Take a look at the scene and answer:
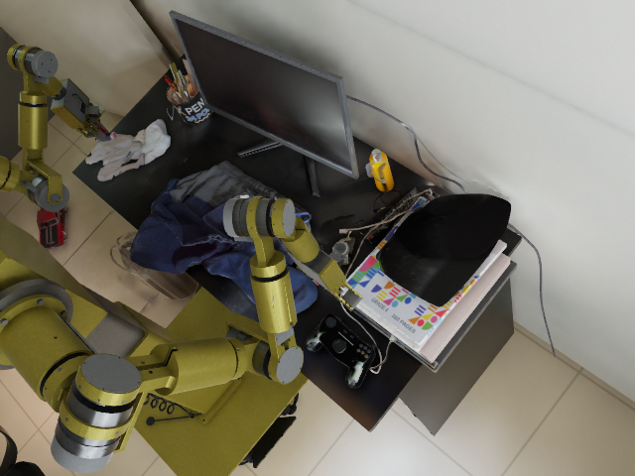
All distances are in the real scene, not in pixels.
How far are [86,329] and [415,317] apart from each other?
654 mm

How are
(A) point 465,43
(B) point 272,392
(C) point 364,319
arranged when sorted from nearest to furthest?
(A) point 465,43, (C) point 364,319, (B) point 272,392

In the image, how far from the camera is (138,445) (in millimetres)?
2339

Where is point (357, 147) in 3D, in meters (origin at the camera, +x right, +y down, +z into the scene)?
(0.103, -0.233, 1.688)

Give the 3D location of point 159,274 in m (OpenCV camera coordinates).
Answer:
(-0.555, 0.127, 2.308)

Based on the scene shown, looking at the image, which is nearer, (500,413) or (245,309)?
(245,309)

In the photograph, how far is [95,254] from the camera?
9.002 ft

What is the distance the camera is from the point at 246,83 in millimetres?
1555

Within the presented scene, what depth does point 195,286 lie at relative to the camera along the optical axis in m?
2.504

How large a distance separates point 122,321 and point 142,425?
69.5 cm

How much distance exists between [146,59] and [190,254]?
969 millimetres

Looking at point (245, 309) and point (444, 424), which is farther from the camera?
point (444, 424)

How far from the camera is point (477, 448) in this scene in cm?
201.7

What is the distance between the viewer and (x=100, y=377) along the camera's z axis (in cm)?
96.1

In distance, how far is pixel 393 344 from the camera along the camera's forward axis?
4.756ft

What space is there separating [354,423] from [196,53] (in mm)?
1266

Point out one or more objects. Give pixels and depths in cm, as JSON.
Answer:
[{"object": "white cloth", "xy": [157, 138], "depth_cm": 186.5}, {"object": "computer monitor", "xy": [305, 113], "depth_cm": 148.6}, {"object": "black game controller", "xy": [332, 337], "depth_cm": 144.9}, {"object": "black cap", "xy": [488, 217], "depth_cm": 135.5}]

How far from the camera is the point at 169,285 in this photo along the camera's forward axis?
2.382 m
